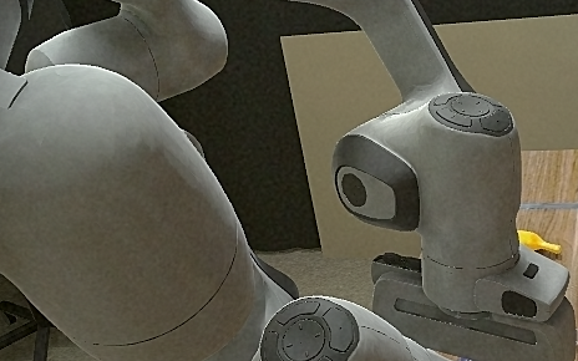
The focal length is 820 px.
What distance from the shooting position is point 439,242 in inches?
27.29

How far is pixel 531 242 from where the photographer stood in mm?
1090

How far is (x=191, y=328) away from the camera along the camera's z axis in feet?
1.362

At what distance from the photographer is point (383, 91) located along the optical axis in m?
2.674

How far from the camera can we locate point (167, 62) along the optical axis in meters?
1.019

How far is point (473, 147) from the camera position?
640 millimetres

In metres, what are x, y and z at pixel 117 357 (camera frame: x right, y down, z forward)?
(-0.087, 0.091, 0.425)

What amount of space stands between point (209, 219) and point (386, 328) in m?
0.242

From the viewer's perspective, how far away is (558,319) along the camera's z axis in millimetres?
691

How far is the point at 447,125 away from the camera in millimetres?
648

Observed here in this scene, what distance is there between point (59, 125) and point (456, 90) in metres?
0.506

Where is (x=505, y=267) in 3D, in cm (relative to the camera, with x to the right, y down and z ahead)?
(18.7, 7.4, 69.0)

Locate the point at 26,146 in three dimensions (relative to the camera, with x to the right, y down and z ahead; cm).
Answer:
(-10.3, -1.3, 34.5)

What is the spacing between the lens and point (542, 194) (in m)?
1.260
